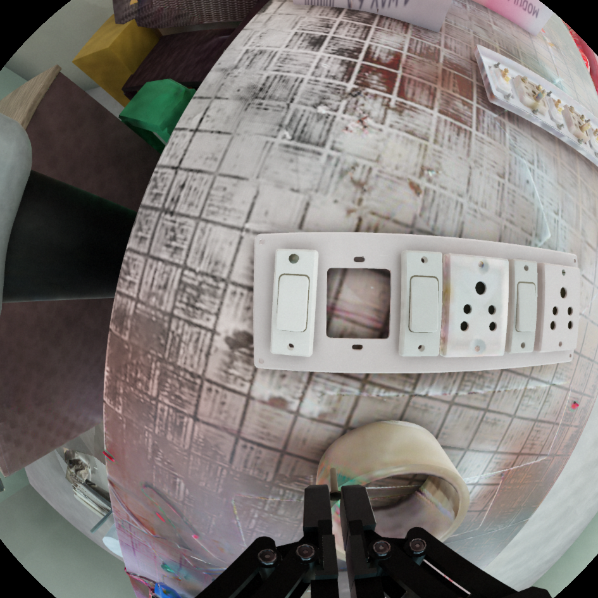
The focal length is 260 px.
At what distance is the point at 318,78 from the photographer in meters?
0.153

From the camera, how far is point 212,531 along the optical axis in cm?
16.9

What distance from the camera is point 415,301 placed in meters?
0.128

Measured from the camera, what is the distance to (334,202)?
155 mm

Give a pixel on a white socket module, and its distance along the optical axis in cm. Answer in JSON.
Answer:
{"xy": [464, 302], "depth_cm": 12.4}

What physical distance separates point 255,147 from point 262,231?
0.202 ft

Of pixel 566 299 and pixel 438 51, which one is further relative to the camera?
pixel 438 51

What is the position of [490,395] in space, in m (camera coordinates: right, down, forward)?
(0.138, 0.069, 0.147)

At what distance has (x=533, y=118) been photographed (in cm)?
12.2

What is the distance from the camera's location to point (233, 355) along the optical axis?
16.2 centimetres

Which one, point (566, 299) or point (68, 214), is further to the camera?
point (68, 214)

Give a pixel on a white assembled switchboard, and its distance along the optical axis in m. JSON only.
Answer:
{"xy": [501, 81], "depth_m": 0.124}

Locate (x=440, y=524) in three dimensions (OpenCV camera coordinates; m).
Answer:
(0.089, 0.143, 0.106)

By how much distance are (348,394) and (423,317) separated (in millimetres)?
67

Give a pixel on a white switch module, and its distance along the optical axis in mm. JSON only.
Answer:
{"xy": [415, 304], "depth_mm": 128}

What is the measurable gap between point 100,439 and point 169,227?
6.239 ft

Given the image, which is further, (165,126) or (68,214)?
(165,126)

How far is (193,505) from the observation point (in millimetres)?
170

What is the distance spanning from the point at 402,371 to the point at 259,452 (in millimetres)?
111

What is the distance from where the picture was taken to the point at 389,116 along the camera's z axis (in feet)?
0.491
